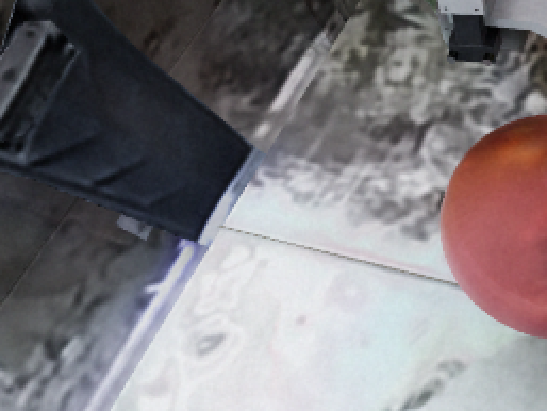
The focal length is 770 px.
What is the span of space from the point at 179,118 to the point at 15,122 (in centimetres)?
20.1

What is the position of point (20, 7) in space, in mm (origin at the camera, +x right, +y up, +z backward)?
(-284, 223, -872)

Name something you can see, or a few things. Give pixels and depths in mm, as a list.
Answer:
- dark grey plastic fairing [54, 103]: 921 mm

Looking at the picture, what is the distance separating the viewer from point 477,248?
0.474m

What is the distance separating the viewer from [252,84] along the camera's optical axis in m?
1.180

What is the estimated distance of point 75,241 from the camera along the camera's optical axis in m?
1.147

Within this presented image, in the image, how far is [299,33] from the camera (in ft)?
3.947

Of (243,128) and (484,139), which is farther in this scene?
(243,128)

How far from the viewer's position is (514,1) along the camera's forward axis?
13.00 inches

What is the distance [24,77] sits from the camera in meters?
0.849

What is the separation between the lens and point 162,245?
1.065 meters

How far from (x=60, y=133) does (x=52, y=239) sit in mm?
303

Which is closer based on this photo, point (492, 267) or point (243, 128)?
point (492, 267)

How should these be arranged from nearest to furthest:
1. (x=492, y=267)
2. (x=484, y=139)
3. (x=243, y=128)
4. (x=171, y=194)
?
(x=492, y=267), (x=484, y=139), (x=171, y=194), (x=243, y=128)

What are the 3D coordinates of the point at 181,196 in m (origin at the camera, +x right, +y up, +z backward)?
(-0.113, 0.011, -0.967)

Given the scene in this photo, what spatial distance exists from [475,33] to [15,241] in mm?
925

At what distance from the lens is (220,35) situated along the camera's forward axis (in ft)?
4.234

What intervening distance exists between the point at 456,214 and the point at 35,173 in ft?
1.753
